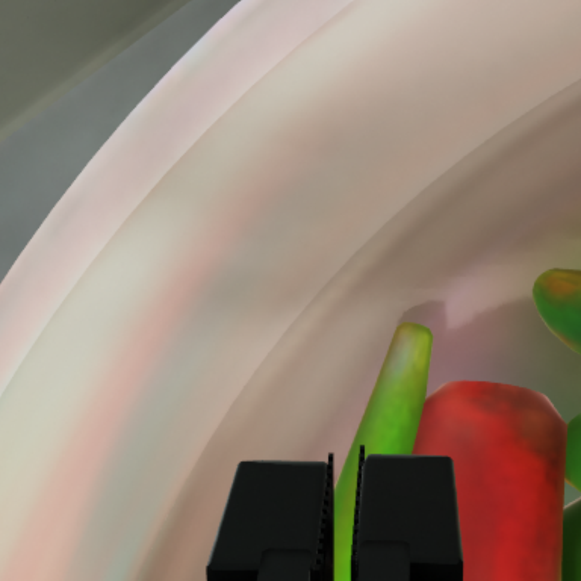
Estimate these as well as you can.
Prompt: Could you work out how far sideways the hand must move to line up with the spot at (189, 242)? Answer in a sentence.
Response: The side offset from the fingertips to the spot at (189, 242) works out to 0.7 in to the left.

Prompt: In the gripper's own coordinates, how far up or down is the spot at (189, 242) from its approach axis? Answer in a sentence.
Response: Measured in the wrist cam image, the spot at (189, 242)'s vertical distance from the end effector's aim line is 0.7 in up.

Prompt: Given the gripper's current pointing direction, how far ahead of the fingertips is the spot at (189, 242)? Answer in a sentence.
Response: In the gripper's forward direction, the gap from the tips to the spot at (189, 242) measures 0.8 in.

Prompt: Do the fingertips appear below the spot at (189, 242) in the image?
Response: Yes.

